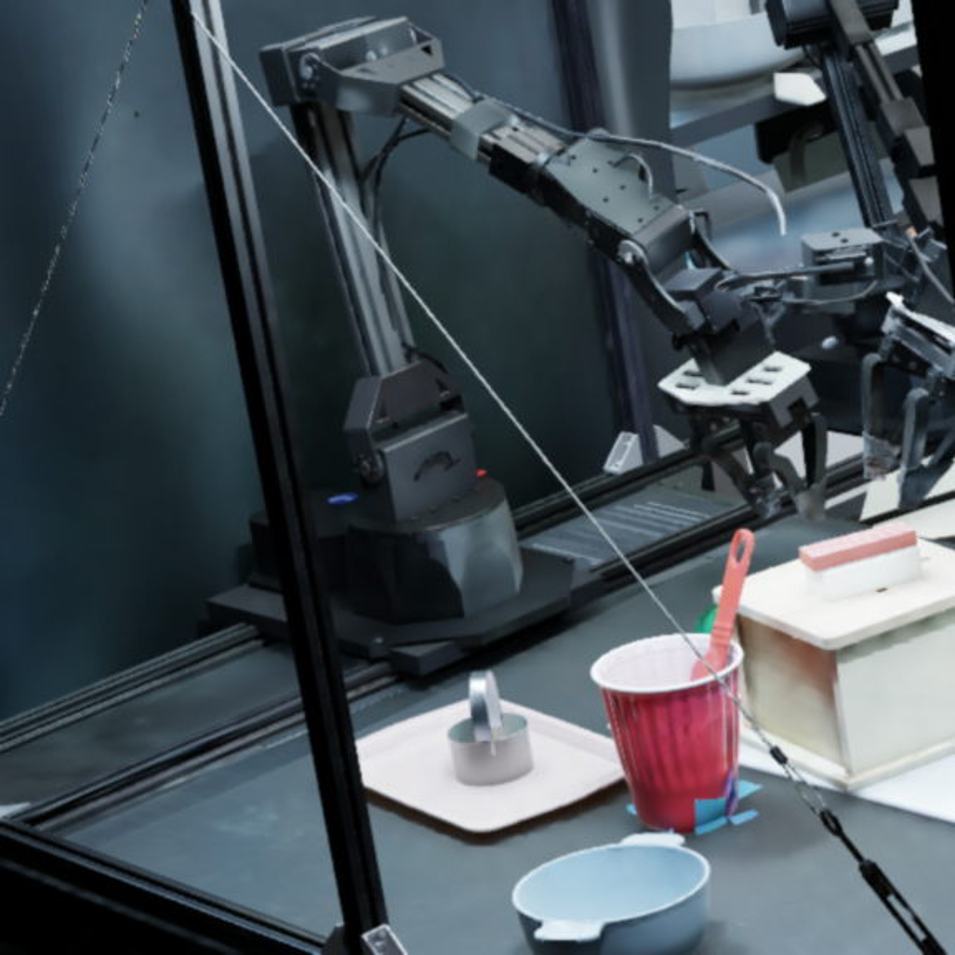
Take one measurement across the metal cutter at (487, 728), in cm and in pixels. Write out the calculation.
Actual size ≈ 7.9 cm
Edges: (477, 671), (497, 785)
Size in the image = √((497 − 477)² + (785 − 671)²) = 116 px
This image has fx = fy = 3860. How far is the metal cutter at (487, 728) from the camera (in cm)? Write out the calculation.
Distance = focal length × actual size ÷ size in the image = 3860 × 7.9 ÷ 116 = 262.9 cm
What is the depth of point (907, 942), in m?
2.31
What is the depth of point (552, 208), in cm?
270.3
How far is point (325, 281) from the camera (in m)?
3.06
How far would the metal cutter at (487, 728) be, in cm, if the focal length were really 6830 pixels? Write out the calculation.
Distance = focal length × actual size ÷ size in the image = 6830 × 7.9 ÷ 116 = 465.1 cm
